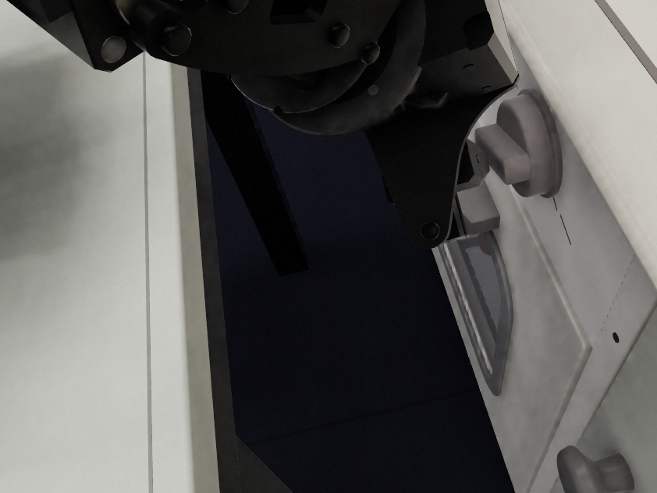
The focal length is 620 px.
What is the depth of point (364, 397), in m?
0.690
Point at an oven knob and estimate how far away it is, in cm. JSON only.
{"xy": [528, 167], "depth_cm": 22.9}
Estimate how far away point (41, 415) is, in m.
0.147
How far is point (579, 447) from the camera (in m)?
0.288
